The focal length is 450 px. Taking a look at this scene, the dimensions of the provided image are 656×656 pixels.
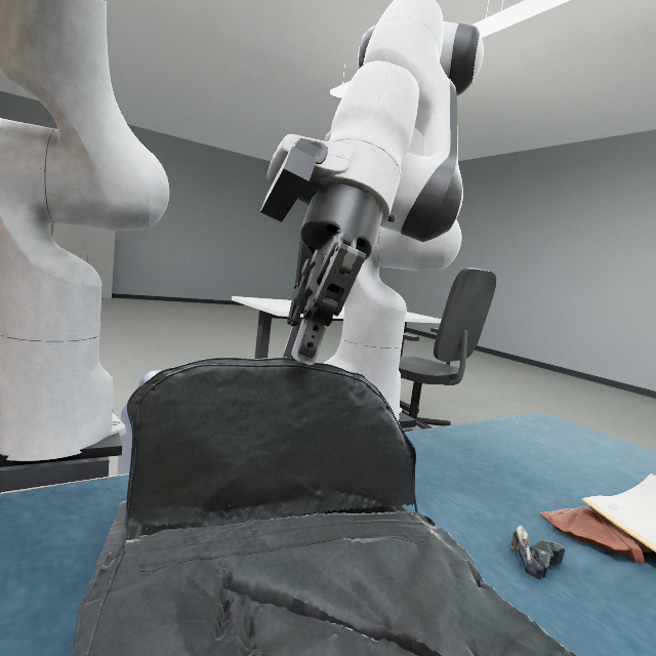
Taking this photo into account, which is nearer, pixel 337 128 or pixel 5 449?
pixel 337 128

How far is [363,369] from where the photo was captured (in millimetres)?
774

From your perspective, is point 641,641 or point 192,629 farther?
point 641,641

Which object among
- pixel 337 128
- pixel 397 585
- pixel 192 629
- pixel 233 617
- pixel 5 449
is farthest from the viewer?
pixel 5 449

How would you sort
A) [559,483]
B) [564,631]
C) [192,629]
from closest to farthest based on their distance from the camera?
[192,629] → [564,631] → [559,483]

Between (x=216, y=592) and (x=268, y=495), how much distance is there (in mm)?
108

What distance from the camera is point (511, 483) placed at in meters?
0.638

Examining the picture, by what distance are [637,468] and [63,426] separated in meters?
0.874

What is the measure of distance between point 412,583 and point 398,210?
0.393 metres

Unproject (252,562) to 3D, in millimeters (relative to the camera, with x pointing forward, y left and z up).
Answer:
(327, 55, -171)

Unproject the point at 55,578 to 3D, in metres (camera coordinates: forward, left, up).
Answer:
(0.358, 0.217, -0.200)

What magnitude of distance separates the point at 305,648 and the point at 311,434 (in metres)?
0.175

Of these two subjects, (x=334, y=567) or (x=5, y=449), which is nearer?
(x=334, y=567)

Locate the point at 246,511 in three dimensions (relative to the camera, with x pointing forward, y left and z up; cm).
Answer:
(39.0, 7.1, -16.0)

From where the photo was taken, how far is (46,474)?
1.750 ft

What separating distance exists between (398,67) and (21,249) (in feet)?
1.502

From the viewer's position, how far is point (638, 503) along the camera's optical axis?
56.2cm

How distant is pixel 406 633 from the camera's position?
0.913 feet

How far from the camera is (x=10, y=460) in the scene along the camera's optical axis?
1.710ft

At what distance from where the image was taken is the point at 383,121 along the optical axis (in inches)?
17.69

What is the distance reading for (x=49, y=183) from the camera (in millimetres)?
500

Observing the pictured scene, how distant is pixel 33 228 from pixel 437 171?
472 millimetres

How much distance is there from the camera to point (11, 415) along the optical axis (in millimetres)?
523
